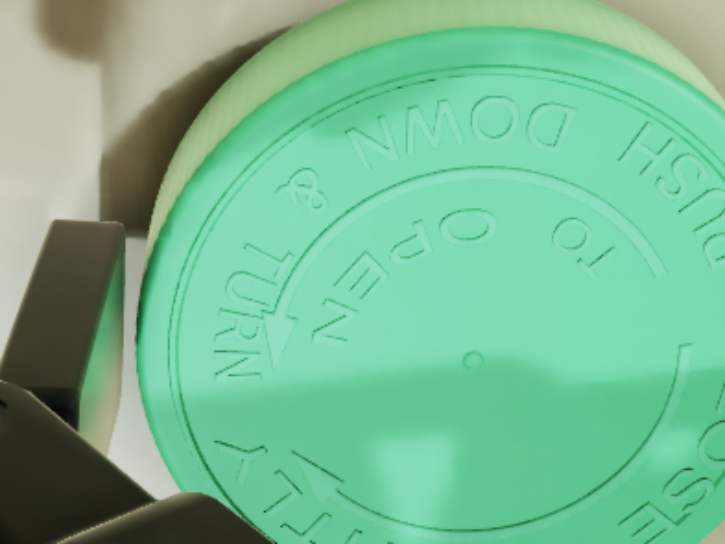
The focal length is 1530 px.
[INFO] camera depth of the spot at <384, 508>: 17 cm
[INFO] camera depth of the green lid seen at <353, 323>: 16 cm
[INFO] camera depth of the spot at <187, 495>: 10 cm
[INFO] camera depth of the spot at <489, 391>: 16 cm
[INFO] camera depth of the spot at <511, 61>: 15 cm
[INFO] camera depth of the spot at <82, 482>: 10 cm
